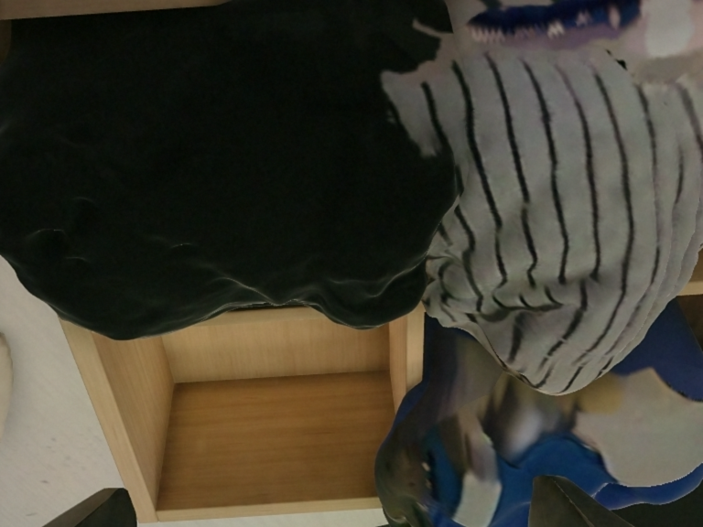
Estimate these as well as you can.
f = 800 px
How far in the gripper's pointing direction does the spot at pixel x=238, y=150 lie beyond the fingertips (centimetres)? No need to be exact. 3 cm in the pointing direction.
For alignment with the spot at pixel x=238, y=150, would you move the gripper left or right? Left.
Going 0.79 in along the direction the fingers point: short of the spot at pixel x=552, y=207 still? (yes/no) Yes.
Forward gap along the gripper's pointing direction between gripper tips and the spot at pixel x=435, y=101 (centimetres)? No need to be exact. 3 cm or so.
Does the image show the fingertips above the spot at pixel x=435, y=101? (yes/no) No.
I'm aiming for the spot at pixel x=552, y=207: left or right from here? Right, that's it.
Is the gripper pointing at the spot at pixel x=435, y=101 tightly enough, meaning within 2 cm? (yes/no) No.
